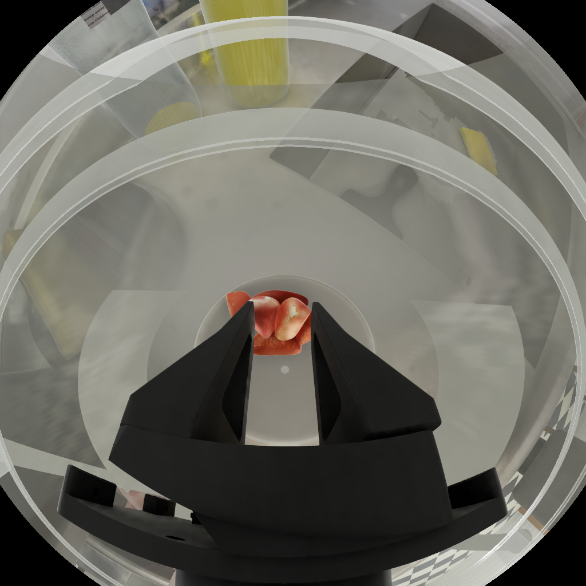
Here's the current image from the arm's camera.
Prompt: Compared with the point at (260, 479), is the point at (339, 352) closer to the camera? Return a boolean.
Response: False

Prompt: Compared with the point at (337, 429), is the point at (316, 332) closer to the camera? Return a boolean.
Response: False

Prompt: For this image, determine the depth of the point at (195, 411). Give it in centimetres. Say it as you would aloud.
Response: Four centimetres

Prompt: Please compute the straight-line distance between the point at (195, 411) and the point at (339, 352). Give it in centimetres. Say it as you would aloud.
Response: Four centimetres

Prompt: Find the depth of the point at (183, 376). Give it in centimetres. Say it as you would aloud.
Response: Five centimetres

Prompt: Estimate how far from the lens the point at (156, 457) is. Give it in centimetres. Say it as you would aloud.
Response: Three centimetres

